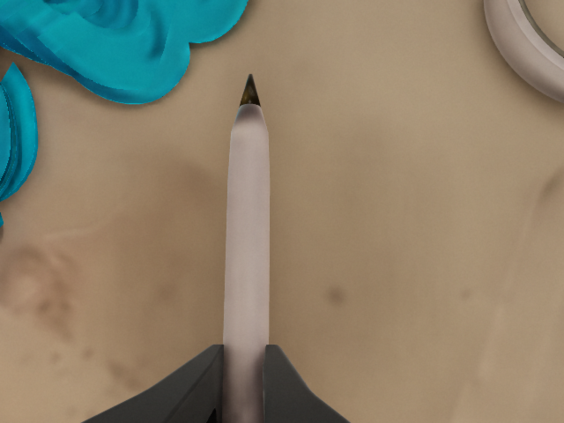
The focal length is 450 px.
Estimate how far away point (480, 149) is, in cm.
17.1
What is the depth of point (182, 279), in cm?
16.0
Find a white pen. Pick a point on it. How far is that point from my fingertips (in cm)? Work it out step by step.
Where the fingertips would meet: pixel (245, 368), depth ≈ 10.4 cm
White pen: pixel (256, 275), depth ≈ 10.2 cm
Ahead = object depth − fingertip depth = 10.2 − 10.4 = -0.2 cm
Right of the fingertips ≈ 0.2 cm
Down from the fingertips ≈ -2.2 cm
Distance = √(ahead² + right² + down²) = √((-0.2)² + 0.2² + (-2.2)²) = 2.2 cm
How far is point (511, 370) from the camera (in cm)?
15.3
